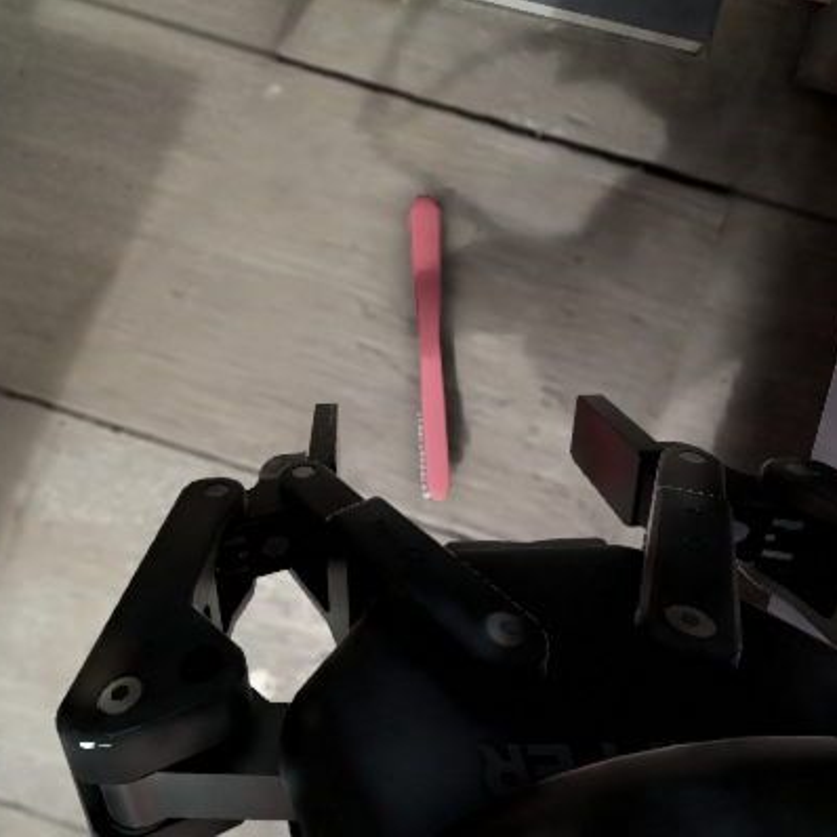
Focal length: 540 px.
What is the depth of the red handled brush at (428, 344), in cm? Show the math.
True size ~ 12.8 cm
Opposite edges: (424, 195), (434, 498)
Size in the image = sqrt((434 - 424)**2 + (498 - 195)**2) = 303 px
Distance from the camera = focal length * true size / size in the image = 540 * 12.8 / 303 = 22.8 cm
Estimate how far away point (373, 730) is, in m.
0.066
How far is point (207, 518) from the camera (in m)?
0.104
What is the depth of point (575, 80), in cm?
23.9
